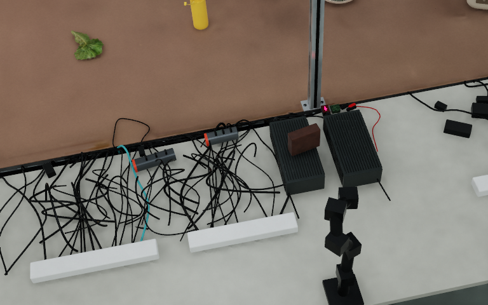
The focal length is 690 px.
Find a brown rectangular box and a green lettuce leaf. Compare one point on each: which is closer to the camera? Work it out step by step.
Brown rectangular box: at (306, 143), depth ≈ 229.3 cm
Green lettuce leaf: at (87, 49), depth ≈ 277.0 cm
Compare the depths: 229.3 < 277.0
Answer: brown rectangular box
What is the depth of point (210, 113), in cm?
254.7
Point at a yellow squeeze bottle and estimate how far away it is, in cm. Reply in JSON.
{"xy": [198, 22], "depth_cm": 279.4}
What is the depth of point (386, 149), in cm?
240.6
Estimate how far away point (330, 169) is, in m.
2.367
